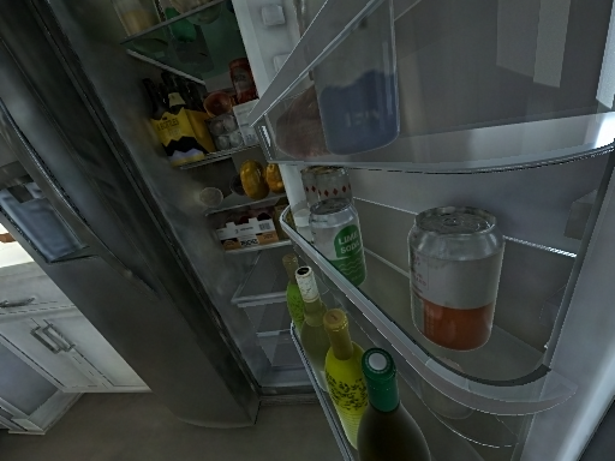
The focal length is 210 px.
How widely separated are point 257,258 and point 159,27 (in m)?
0.889

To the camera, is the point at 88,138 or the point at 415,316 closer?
the point at 415,316

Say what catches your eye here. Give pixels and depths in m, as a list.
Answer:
- cardboard box [251, 221]: 0.800 m
- yellow bottle carton [189, 125]: 0.615 m
- dark grey refrigerator [126, 247]: 0.550 m
- dark wine bottle [384, 407]: 0.180 m

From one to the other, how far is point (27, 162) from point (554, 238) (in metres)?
0.777

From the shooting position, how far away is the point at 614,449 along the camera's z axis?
0.122 meters

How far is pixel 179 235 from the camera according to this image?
0.657m

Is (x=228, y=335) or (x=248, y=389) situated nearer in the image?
(x=228, y=335)

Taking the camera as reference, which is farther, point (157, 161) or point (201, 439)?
point (201, 439)

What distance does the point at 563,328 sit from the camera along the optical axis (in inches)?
3.58

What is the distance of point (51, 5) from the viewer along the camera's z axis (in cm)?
43.6

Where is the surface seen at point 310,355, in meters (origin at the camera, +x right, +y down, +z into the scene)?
(0.005, 0.223, 0.374)

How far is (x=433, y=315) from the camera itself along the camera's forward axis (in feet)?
0.602

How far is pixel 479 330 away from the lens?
0.175 m

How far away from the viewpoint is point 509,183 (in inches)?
6.36

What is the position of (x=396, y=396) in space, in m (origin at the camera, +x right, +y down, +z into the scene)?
(0.077, 0.143, 0.181)

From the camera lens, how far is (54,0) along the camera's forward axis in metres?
0.442

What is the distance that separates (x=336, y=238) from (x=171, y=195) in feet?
2.006

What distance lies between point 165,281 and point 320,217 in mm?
579
